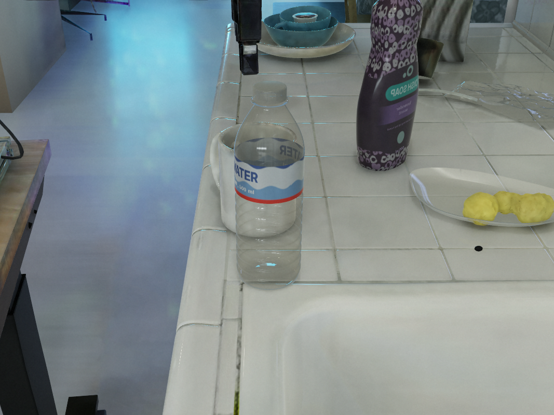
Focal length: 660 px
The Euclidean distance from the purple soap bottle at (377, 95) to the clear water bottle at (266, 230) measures 28.3 centimeters.
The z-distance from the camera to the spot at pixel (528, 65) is 121.2 centimeters.
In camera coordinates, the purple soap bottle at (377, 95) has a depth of 78.6 centimeters.
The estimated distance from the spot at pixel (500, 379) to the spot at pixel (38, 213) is 217.4 centimeters.
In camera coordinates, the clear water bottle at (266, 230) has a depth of 58.7 centimeters.
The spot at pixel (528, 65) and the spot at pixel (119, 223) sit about 165.8 centimeters from each other.
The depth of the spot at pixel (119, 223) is 245.3 centimeters.
